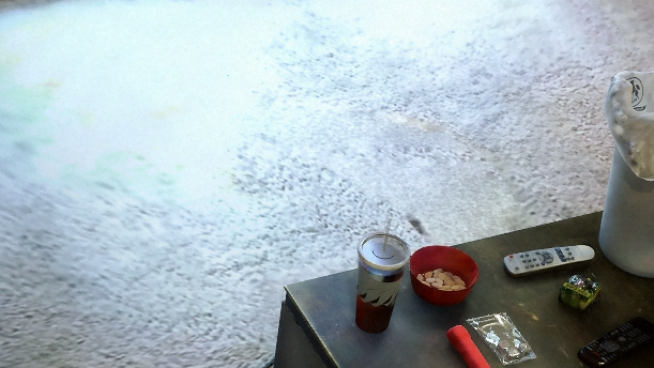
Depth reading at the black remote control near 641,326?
About 8.5 ft from the camera.
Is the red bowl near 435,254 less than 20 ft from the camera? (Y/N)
Y
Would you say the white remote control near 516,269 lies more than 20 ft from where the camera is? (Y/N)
N
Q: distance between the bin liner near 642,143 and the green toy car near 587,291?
The distance is about 0.9 ft.
